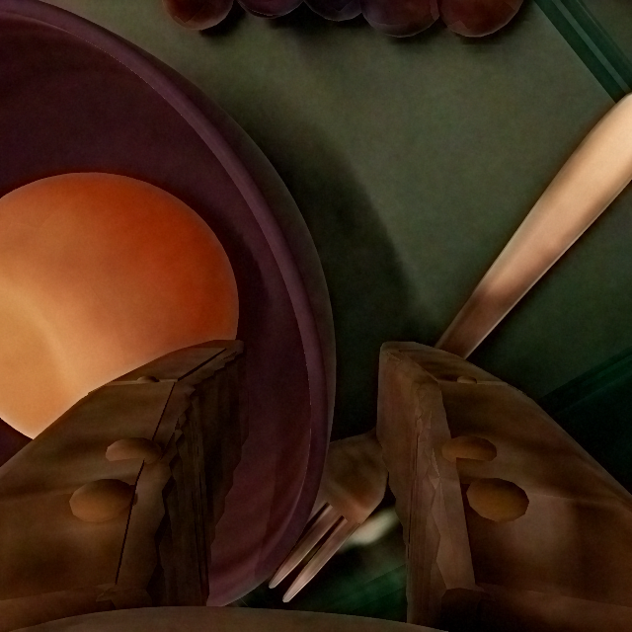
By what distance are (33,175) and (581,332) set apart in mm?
161

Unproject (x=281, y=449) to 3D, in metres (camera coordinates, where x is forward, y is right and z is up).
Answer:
(0.189, -0.009, -0.036)

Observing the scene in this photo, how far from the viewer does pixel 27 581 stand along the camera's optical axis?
0.225ft

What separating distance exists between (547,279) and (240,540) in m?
0.102

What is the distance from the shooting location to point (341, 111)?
0.591 ft

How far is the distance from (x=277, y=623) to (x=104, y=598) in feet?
0.082

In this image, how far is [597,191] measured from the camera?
0.513 feet

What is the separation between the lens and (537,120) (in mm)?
161

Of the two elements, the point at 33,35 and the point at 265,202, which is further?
the point at 33,35

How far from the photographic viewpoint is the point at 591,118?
0.510 feet

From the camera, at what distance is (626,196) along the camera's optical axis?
15.8 cm

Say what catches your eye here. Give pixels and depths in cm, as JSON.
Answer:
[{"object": "fork", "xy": [606, 151], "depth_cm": 15.4}]

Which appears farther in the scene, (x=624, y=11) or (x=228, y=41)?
(x=228, y=41)

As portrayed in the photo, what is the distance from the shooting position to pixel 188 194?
19.9 centimetres

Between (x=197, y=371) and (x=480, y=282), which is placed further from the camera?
(x=480, y=282)

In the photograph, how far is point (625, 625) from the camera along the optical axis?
0.220ft

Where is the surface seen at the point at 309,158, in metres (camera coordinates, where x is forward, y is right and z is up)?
(0.189, -0.002, 0.042)

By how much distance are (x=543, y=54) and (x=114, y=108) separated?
0.356ft
